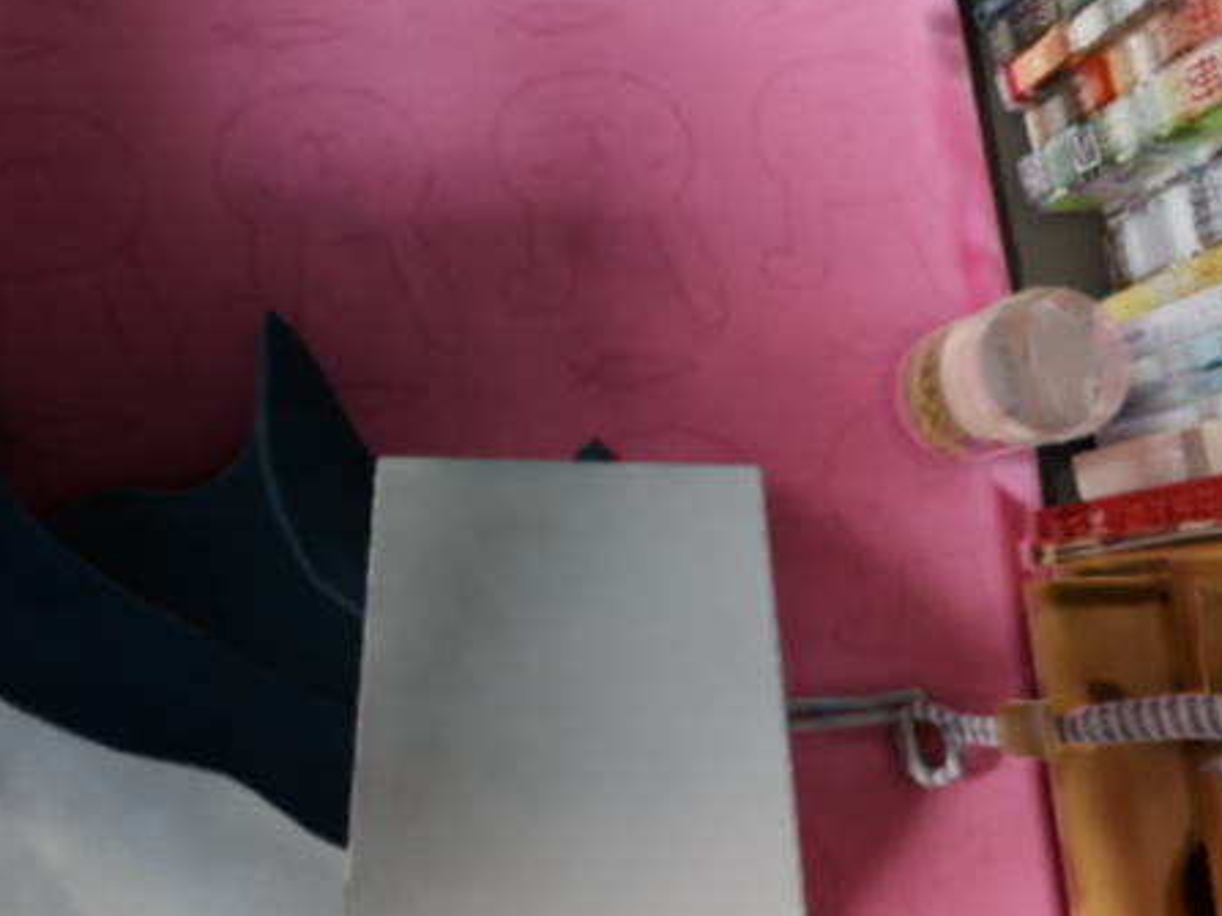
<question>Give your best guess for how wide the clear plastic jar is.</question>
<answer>4.8 centimetres.</answer>
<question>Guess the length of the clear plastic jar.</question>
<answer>8.0 centimetres.</answer>
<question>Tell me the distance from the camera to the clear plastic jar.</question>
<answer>46.8 centimetres.</answer>
